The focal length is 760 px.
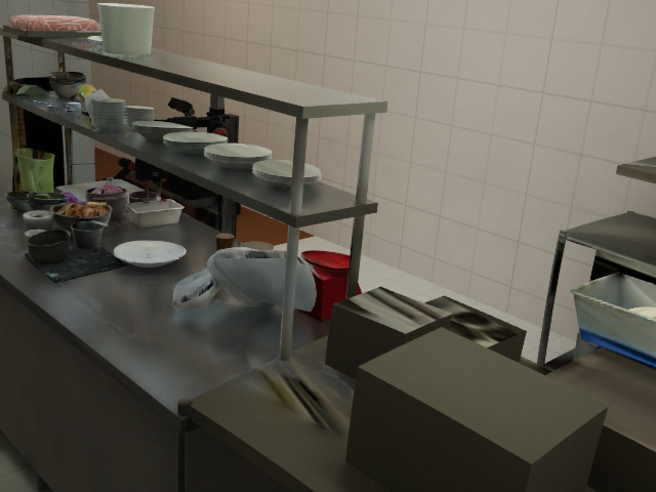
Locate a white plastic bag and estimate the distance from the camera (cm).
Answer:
(233, 268), 243.5 cm

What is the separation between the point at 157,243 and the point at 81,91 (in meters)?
0.776

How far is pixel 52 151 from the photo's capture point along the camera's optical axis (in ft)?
14.211

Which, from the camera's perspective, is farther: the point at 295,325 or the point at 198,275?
the point at 198,275

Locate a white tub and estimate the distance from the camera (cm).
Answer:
[126,22], 259.4 cm

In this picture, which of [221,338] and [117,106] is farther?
[117,106]

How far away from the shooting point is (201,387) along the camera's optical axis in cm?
202.5

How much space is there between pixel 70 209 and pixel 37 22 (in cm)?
74.6

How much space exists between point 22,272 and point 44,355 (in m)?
0.341

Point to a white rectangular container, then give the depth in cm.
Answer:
(139,217), 320.5 cm

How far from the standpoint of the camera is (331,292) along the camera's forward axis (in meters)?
2.466

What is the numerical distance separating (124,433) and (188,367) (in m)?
0.273

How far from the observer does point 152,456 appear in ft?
6.772

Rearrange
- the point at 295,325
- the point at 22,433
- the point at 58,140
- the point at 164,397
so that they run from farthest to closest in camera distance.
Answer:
the point at 58,140, the point at 22,433, the point at 295,325, the point at 164,397

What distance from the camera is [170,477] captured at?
2005mm

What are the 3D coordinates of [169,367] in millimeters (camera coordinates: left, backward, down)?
(439, -2117, 337)

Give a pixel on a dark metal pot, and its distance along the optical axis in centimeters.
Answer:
(45, 250), 272.9 centimeters

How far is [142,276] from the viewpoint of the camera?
272.6 centimetres

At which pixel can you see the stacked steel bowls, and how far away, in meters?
(69, 83), 3.317 meters

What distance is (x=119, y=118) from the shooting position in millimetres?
2770

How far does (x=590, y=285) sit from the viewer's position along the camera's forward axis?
3248 millimetres

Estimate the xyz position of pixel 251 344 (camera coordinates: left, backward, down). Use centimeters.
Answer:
(22.8, -228.3, 29.6)
